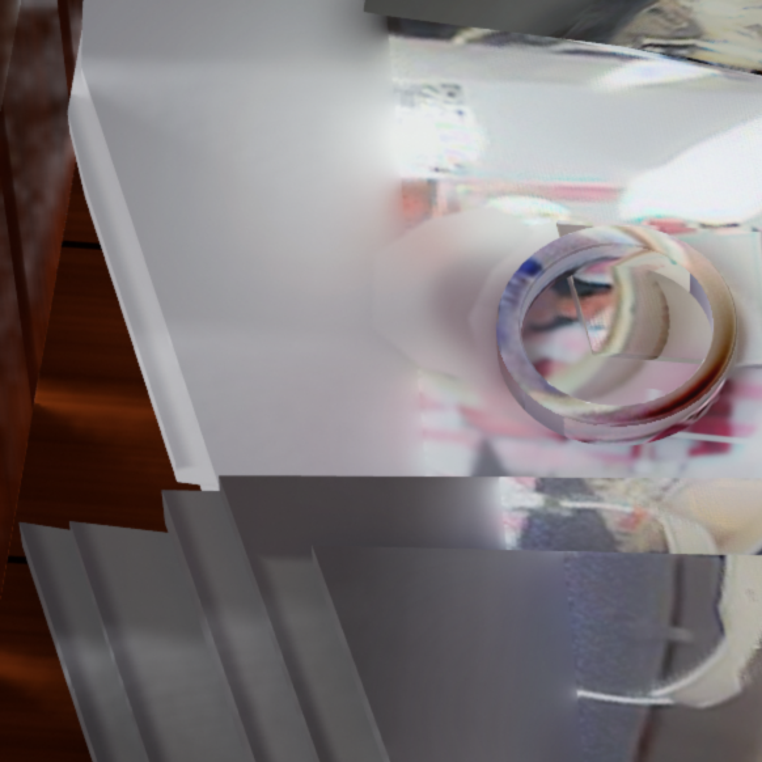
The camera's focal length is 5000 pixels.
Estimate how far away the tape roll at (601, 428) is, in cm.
184.6
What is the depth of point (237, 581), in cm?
180.6
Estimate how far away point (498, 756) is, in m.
1.74
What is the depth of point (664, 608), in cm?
177.3
